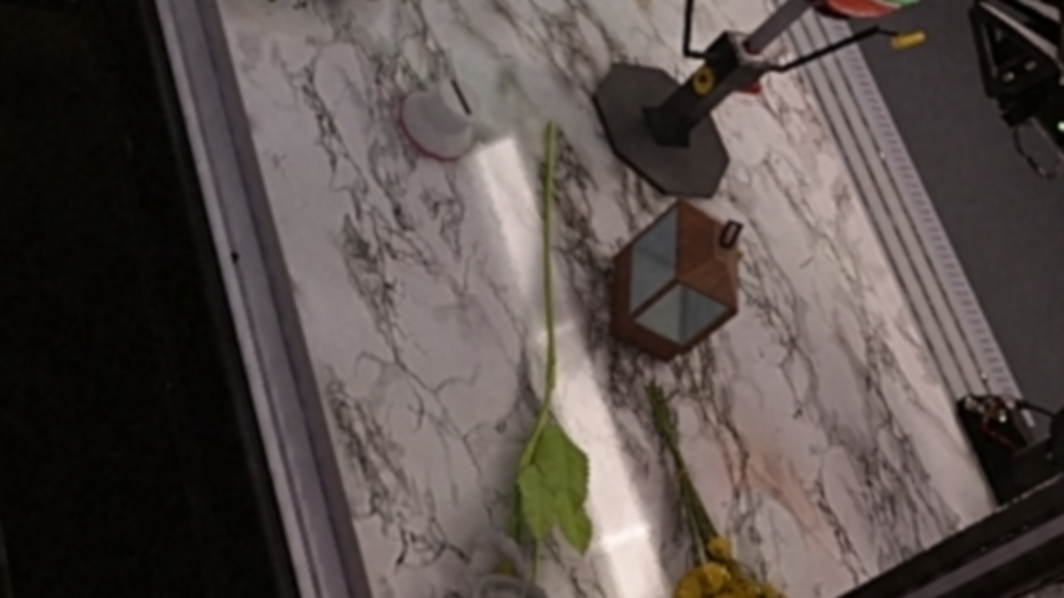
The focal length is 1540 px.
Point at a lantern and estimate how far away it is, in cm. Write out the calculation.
Location: (683, 253)
Endpoints: (668, 361), (684, 200)
Size in the image = √((684 - 668)² + (361 - 200)²) = 162 px
Physical size ≈ 13.9 cm
Depth = focal length × physical size / size in the image = 1540 × 13.9 / 162 = 132.1 cm
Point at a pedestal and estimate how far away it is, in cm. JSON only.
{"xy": [663, 137], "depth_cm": 145.7}
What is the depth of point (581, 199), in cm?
136.9
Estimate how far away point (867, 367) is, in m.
1.48
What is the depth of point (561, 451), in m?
1.17
